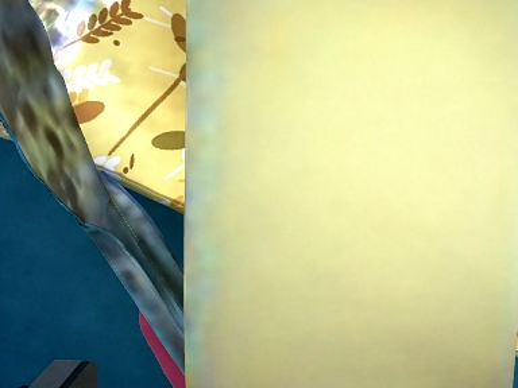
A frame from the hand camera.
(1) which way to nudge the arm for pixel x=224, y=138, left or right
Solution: left
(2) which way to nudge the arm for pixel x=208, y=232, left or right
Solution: left
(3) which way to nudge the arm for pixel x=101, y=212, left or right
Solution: left
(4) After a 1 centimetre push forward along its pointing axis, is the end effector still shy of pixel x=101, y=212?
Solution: yes
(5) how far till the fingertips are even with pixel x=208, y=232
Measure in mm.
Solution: about 6 millimetres
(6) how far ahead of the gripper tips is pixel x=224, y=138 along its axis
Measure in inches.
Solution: about 0.2 inches
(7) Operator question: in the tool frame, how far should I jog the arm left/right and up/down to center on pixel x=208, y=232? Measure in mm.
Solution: left by 22 millimetres / up by 33 millimetres
